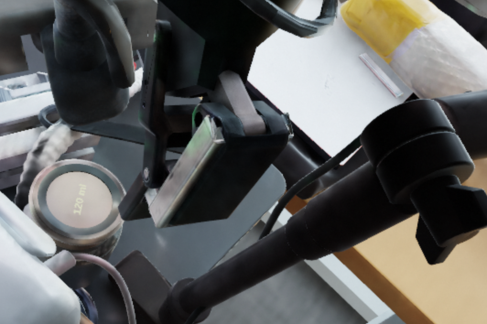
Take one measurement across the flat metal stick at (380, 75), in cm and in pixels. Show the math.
Real size ≈ 5.9 cm
Edge pixels: (361, 54), (400, 97)
Size in the image = √((400 − 361)² + (97 − 54)²) = 58 px
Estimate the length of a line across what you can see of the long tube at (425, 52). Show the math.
Real size ≈ 7.9 cm
Edge pixels: (400, 79), (455, 21)
Size in the image = √((455 − 400)² + (79 − 21)²) = 80 px
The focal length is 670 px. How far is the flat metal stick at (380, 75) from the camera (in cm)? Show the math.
Distance = focal length × real size ÷ size in the image = 670 × 5.9 ÷ 58 = 68.2 cm
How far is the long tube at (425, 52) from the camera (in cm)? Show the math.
Distance = focal length × real size ÷ size in the image = 670 × 7.9 ÷ 80 = 66.2 cm
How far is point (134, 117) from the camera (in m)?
0.514
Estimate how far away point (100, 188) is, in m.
0.384
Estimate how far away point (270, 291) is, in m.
1.385
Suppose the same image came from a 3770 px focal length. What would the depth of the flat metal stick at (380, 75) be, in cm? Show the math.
Distance = focal length × real size ÷ size in the image = 3770 × 5.9 ÷ 58 = 383.5 cm
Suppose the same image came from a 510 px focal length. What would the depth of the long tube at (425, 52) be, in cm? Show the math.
Distance = focal length × real size ÷ size in the image = 510 × 7.9 ÷ 80 = 50.4 cm
